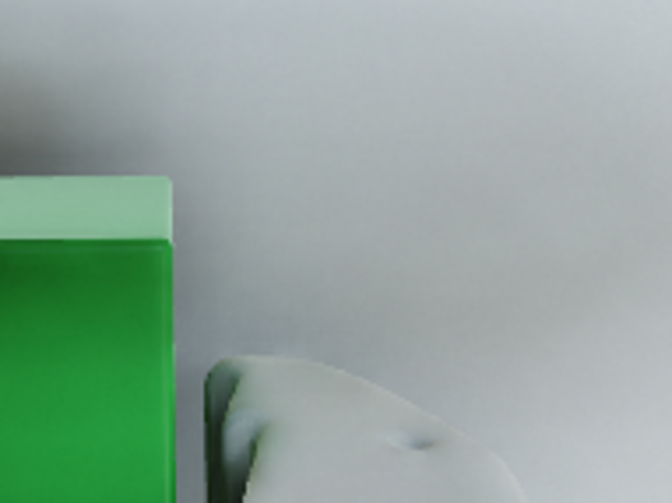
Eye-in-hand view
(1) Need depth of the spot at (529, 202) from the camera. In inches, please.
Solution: 4.2
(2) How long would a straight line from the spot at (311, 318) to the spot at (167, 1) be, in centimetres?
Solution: 2.3
